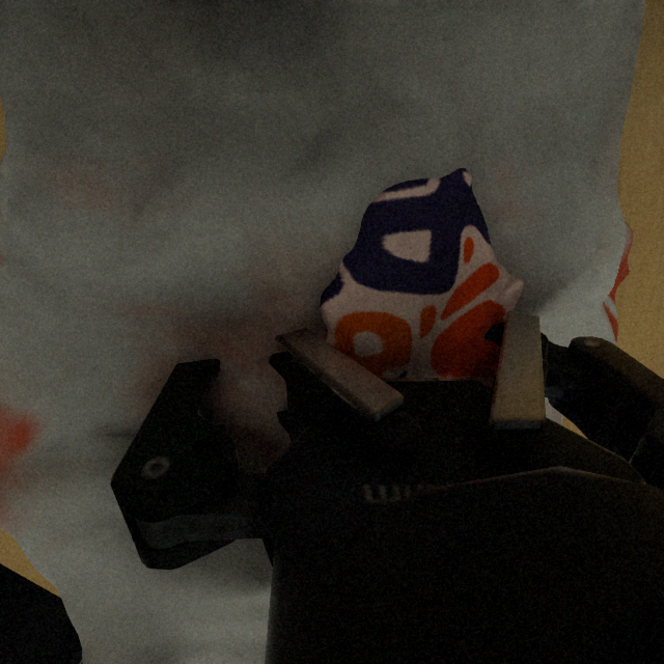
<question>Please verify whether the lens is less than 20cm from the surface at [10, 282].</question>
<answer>yes</answer>
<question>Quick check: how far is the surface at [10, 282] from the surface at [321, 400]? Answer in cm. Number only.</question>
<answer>8.6</answer>
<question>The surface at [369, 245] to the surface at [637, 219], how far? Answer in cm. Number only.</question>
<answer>18.7</answer>
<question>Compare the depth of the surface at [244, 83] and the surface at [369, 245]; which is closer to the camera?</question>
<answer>surface at [244, 83]</answer>
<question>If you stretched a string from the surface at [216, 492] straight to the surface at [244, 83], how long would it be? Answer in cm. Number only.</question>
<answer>8.4</answer>
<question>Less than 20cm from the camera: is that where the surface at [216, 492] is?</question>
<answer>yes</answer>
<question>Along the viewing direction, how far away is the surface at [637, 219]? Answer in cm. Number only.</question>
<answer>19.5</answer>
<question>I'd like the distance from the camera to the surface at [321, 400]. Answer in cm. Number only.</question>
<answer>8.9</answer>
